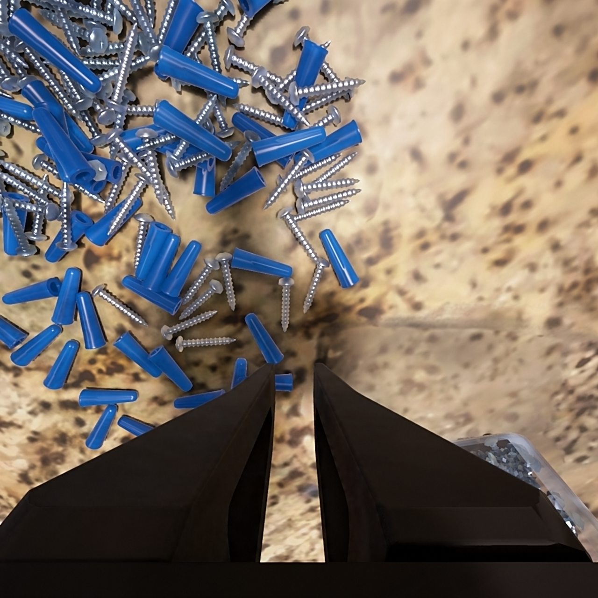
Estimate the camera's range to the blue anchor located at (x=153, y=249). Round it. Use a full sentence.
The camera sees the blue anchor located at (x=153, y=249) at a depth of 15 cm.

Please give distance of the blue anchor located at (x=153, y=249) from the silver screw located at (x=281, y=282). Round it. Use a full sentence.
The distance of the blue anchor located at (x=153, y=249) from the silver screw located at (x=281, y=282) is about 6 cm.

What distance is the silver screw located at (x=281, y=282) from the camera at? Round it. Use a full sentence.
The silver screw located at (x=281, y=282) appears at a camera distance of 16 cm.

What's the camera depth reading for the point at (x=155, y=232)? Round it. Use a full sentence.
The distance between the lens and the point at (x=155, y=232) is 15 cm.

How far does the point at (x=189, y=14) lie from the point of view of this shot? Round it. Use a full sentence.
By my estimate, the point at (x=189, y=14) is 12 cm from the camera.

